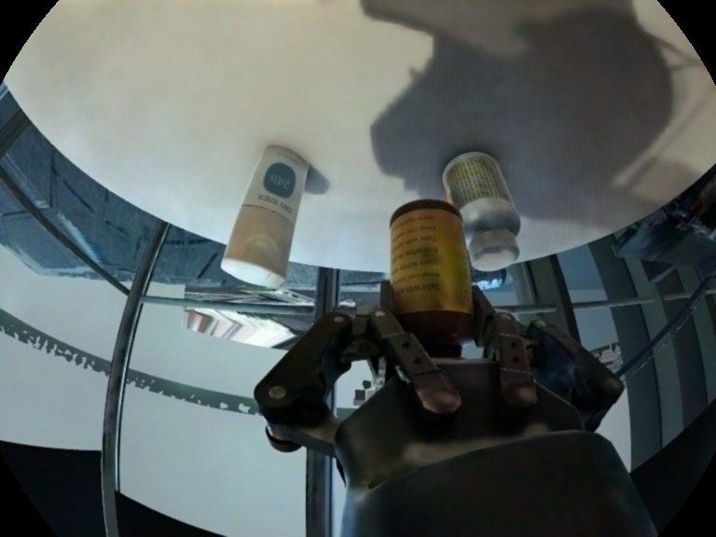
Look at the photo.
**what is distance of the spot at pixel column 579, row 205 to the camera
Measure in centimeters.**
around 25.2 cm

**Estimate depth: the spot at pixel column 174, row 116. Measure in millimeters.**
around 180 mm

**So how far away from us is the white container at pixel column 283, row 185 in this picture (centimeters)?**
around 20.3 cm

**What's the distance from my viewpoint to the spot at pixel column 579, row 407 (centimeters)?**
around 7.0 cm

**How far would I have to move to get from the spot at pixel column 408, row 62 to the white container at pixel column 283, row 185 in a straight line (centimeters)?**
around 13.1 cm

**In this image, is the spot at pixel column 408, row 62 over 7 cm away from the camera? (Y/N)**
Y

